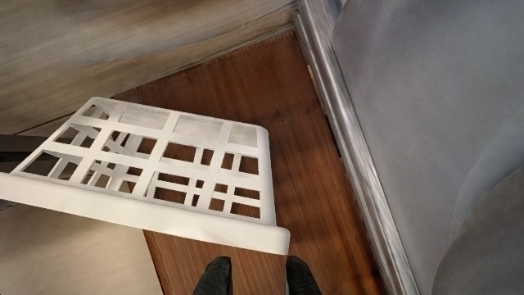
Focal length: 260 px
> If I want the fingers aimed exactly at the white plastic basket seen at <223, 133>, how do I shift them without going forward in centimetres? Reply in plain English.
2.0 centimeters to the left and 7.3 centimeters up to line up with the white plastic basket seen at <223, 133>.
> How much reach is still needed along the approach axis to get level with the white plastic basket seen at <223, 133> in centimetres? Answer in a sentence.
I'd say 2.3 centimeters.
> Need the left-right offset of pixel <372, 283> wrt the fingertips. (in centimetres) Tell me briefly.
8.7 centimeters to the right to line up with pixel <372, 283>.
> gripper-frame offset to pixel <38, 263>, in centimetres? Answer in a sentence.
In the end effector's own frame, reaching pixel <38, 263> takes a move of 30.7 centimeters to the left, 14.7 centimeters down and 18.0 centimeters forward.
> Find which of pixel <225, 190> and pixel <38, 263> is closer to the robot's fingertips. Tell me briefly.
pixel <225, 190>
